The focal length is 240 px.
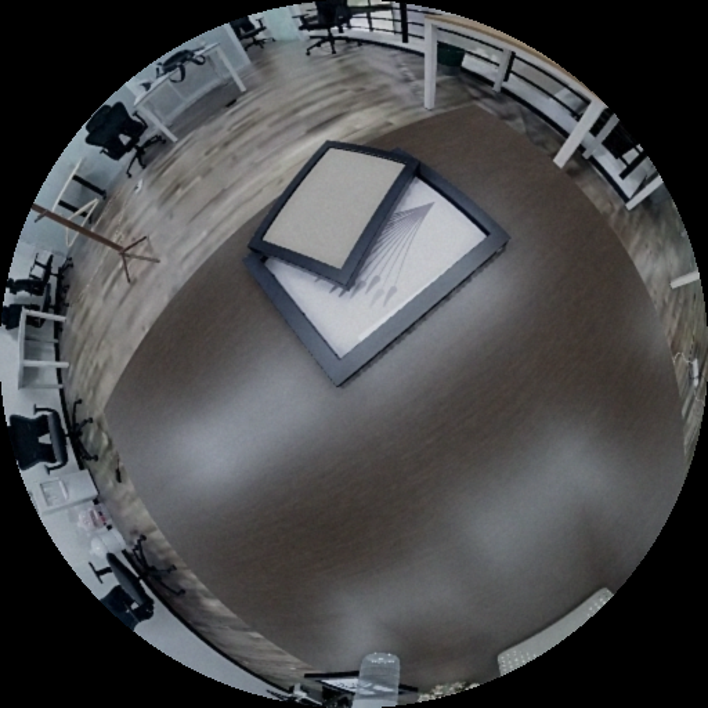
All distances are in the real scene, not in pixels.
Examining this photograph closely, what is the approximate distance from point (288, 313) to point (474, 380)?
0.166 metres

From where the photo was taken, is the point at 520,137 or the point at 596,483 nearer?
the point at 596,483

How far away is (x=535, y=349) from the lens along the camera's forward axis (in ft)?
0.584

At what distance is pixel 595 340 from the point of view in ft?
0.542

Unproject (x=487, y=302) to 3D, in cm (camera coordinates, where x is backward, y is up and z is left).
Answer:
(-18.8, 4.5, -11.6)

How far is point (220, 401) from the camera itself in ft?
0.726

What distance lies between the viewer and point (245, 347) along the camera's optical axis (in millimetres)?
220

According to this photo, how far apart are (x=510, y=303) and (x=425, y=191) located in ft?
0.439

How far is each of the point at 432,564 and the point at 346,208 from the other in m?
0.355

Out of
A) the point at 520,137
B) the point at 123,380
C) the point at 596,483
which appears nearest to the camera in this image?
the point at 596,483

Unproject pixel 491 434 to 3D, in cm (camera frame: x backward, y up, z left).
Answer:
(-18.0, -7.0, -11.9)

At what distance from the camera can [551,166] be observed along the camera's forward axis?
6.98 inches

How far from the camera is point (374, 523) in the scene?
0.191 meters

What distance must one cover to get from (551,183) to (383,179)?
223 mm

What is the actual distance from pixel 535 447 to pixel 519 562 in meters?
0.153

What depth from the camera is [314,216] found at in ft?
0.616

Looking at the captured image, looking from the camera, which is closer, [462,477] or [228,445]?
[462,477]

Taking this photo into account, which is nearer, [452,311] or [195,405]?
[452,311]

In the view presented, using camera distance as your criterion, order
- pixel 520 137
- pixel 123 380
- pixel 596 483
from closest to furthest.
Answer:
pixel 596 483 < pixel 520 137 < pixel 123 380

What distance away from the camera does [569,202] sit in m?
0.173

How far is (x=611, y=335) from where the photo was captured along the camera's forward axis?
0.526 ft

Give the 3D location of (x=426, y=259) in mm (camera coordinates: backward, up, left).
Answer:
(-191, 81, -62)

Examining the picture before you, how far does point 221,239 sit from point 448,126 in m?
1.309
